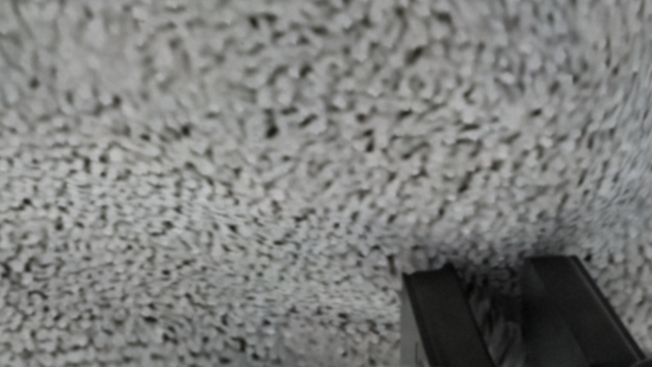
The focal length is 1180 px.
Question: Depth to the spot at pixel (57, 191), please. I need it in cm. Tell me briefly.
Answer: About 16.1cm.

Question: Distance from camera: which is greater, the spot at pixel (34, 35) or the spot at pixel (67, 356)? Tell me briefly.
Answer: The spot at pixel (67, 356) lies farther out.

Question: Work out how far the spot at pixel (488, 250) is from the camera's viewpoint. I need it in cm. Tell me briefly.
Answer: Looks like 16.6cm.

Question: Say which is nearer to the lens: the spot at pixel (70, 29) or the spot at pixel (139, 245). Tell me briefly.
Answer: Should be the spot at pixel (70, 29).

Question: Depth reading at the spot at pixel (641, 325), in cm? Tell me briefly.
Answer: Around 18.2cm.

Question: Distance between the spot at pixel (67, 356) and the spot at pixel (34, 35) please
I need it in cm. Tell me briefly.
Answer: roughly 5.8cm

